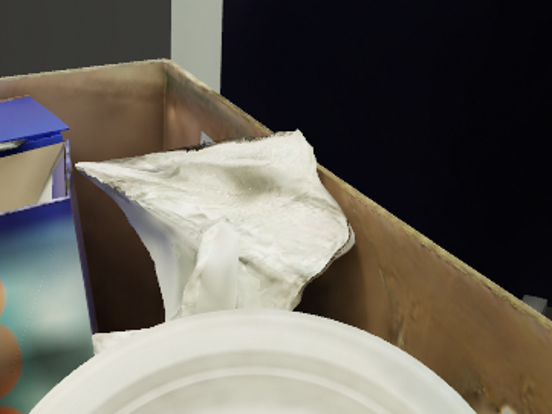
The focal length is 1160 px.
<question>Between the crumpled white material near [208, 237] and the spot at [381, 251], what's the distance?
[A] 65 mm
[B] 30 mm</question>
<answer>A</answer>
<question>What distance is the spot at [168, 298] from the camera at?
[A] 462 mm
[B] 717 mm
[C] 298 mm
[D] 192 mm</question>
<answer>A</answer>
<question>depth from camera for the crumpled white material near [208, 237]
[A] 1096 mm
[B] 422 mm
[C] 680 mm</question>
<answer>B</answer>
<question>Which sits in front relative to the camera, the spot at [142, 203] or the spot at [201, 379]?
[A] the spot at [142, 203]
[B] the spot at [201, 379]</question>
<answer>B</answer>
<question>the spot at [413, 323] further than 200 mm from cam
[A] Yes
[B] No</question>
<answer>A</answer>
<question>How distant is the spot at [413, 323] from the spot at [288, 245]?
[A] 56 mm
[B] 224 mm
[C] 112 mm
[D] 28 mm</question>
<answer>A</answer>
